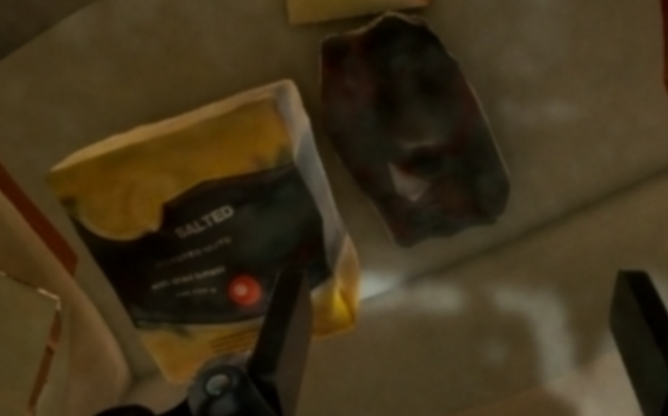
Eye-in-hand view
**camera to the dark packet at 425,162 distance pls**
The depth is 0.361 m.

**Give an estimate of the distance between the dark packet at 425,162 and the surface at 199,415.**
About 0.270 m apart.

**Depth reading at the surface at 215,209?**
Depth: 0.315 m.

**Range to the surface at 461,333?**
It's about 0.381 m away.

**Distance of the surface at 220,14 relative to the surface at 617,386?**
roughly 0.323 m

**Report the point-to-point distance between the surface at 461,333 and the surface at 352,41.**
Roughly 0.210 m.

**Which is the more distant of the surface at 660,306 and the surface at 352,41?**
I'd go with the surface at 352,41.

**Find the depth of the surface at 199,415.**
0.115 m, roughly.

